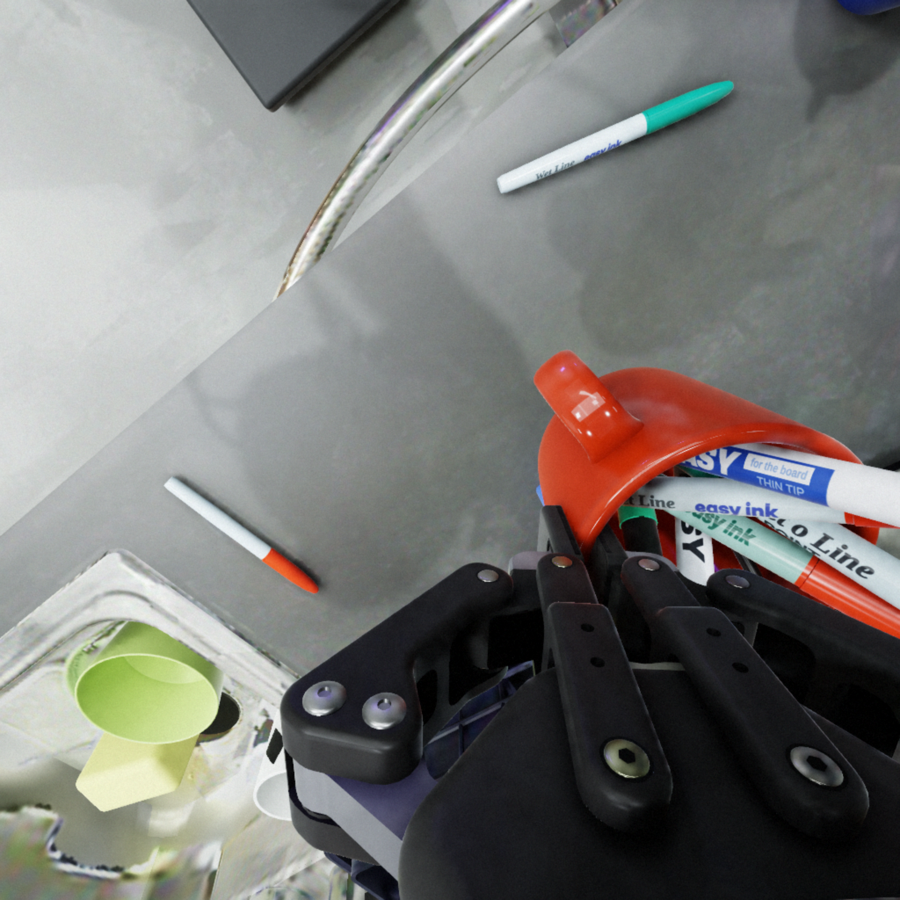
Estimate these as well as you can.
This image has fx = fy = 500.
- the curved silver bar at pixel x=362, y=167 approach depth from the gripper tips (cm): 27.3
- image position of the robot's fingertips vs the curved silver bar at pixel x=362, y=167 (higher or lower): lower
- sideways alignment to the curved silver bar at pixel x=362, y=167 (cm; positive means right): -11.4
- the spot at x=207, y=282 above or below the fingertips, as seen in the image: above
